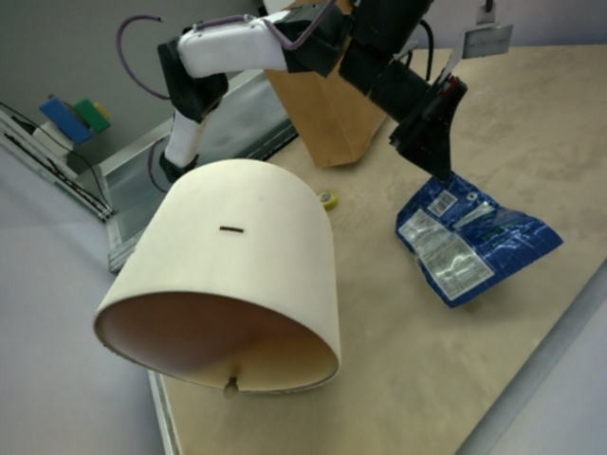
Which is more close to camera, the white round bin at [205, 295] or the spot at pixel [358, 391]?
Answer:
the white round bin at [205, 295]
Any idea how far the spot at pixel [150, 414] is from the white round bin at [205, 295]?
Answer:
around 39.6 cm
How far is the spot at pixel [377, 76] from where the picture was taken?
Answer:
around 33.8 cm
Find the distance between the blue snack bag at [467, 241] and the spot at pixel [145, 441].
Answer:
around 52.4 cm
